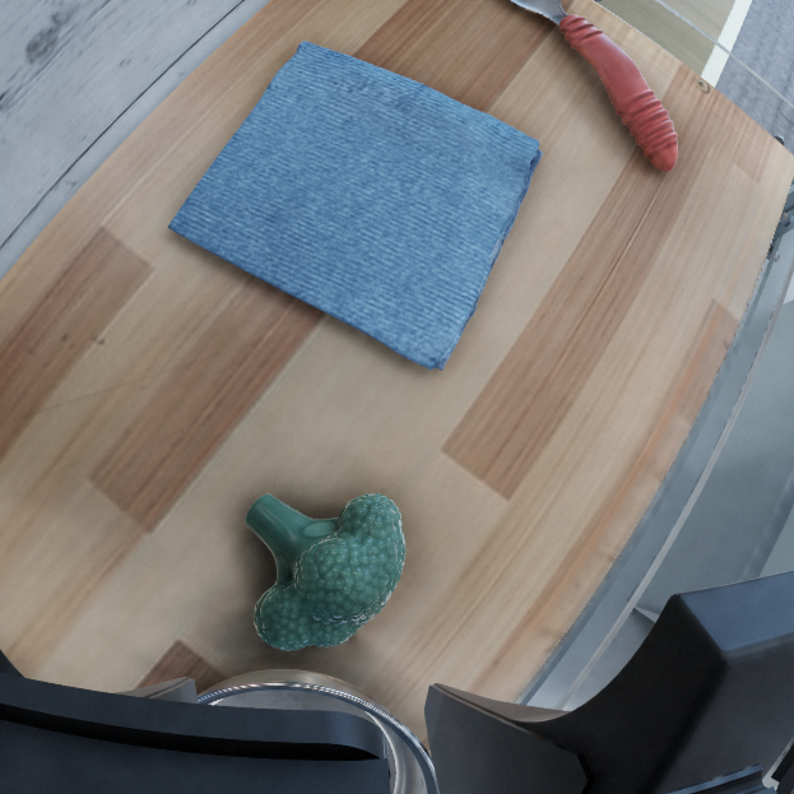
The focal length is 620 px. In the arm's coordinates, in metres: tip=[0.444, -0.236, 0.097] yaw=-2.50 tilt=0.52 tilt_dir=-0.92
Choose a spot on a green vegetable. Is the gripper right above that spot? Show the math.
Green vegetable: at (316, 593)
Going straight down, the gripper lands at: (313, 645)
Gap right in the image ~ 0.001 m
Gap up in the image ~ 0.026 m
Image right, in the arm's axes = (cos(yaw), sin(yaw)) = (cos(-2.50), sin(-2.50)) = (-0.801, -0.598)
Image up, in the arm's axes = (-sin(yaw), cos(yaw)) = (0.598, -0.801)
Move = gap right * image right + gap up * image up = 0.001 * (-0.801, -0.598) + 0.026 * (0.598, -0.801) = (0.015, -0.021) m
Target = tip + move = (0.444, -0.236) + (0.015, -0.021) = (0.459, -0.257) m
Distance to move = sqrt(0.015**2 + (-0.021)**2) = 0.026 m
Lined up (within 0.02 m)? 0.026 >= 0.02, so no
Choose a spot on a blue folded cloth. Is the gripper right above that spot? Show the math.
Blue folded cloth: at (352, 170)
Going straight down, the gripper lands at: (313, 645)
Gap right in the image ~ 0.010 m
Gap up in the image ~ 0.169 m
Image right, in the arm's axes = (cos(yaw), sin(yaw)) = (cos(-2.50), sin(-2.50)) = (-0.801, -0.598)
Image up, in the arm's axes = (-sin(yaw), cos(yaw)) = (0.598, -0.801)
Move = gap right * image right + gap up * image up = 0.010 * (-0.801, -0.598) + 0.169 * (0.598, -0.801) = (0.093, -0.141) m
Target = tip + move = (0.444, -0.236) + (0.093, -0.141) = (0.537, -0.377) m
Distance to move = sqrt(0.093**2 + (-0.141)**2) = 0.169 m
Lined up (within 0.02 m)? 0.169 >= 0.02, so no
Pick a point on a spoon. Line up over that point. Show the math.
Spoon: at (627, 92)
Going straight down, the gripper lands at: (313, 645)
Gap right in the image ~ 0.124 m
Gap up in the image ~ 0.208 m
Image right, in the arm's axes = (cos(yaw), sin(yaw)) = (cos(-2.50), sin(-2.50)) = (-0.801, -0.598)
Image up, in the arm's axes = (-sin(yaw), cos(yaw)) = (0.598, -0.801)
Move = gap right * image right + gap up * image up = 0.124 * (-0.801, -0.598) + 0.208 * (0.598, -0.801) = (0.025, -0.241) m
Target = tip + move = (0.444, -0.236) + (0.025, -0.241) = (0.469, -0.477) m
Distance to move = sqrt(0.025**2 + (-0.241)**2) = 0.242 m
Lined up to begin with (within 0.02 m)? 0.242 >= 0.02, so no
